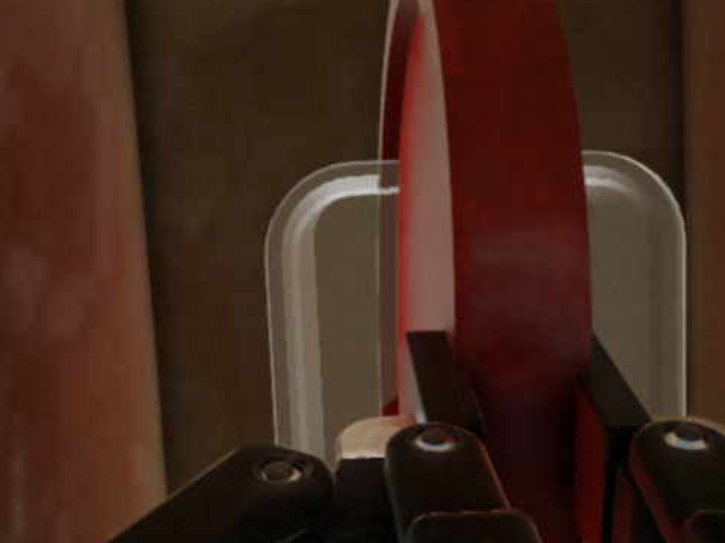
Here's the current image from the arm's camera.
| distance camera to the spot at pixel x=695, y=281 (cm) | 33.6 |
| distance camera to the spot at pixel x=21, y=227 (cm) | 19.3 |
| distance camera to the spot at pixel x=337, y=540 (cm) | 11.9 |
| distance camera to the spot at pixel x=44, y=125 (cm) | 21.9 |
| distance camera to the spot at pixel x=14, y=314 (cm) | 18.4 |
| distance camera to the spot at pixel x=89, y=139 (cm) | 26.1 |
